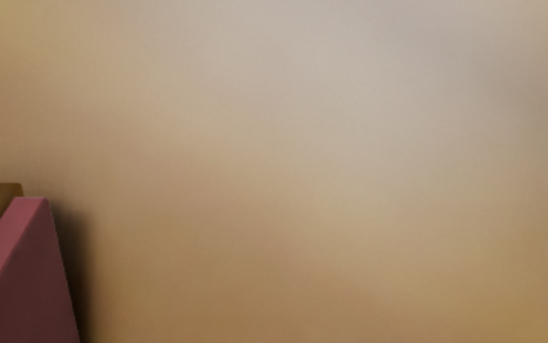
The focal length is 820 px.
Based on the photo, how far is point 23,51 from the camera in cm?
9.6

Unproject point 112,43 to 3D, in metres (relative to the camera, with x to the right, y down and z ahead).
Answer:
(-0.018, -0.015, 0.095)

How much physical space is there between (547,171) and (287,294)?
0.107 ft

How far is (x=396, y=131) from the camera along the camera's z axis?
92 mm

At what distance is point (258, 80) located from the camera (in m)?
0.093

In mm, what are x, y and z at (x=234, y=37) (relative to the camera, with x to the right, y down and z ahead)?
(-5, -15, 93)

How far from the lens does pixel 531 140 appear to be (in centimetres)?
9.0

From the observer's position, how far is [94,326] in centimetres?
9.6

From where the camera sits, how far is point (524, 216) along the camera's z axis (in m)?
0.091

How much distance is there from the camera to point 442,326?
0.092 m

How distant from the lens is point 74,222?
9.6 cm

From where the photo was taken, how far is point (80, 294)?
9.6 centimetres

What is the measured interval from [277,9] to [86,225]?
33 mm

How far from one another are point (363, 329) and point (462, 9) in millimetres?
38

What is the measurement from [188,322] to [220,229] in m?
0.011

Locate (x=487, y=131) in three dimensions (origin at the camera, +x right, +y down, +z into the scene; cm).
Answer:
(2.4, -0.4, 9.1)
